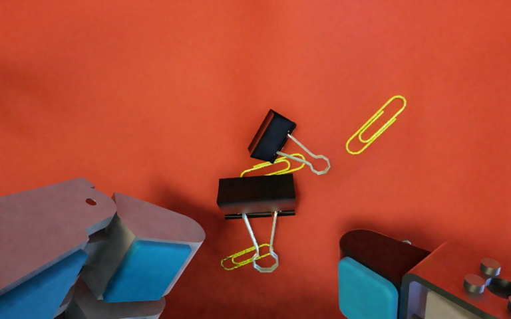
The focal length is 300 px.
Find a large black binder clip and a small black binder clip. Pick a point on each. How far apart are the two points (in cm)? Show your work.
Large black binder clip: pixel (237, 193), depth ≈ 11.7 cm
Small black binder clip: pixel (275, 140), depth ≈ 11.2 cm
Difference across the image ≈ 2.5 cm
Depth difference = 11.7 − 11.2 = 0.5 cm
Distance = √(difference across the image² + depth difference²) = √(2.5² + 0.5²) = 2.5 cm
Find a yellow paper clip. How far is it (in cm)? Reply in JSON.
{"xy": [382, 129], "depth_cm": 11.3}
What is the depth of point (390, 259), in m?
0.086
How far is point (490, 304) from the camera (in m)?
0.063
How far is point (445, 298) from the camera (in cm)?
7.0
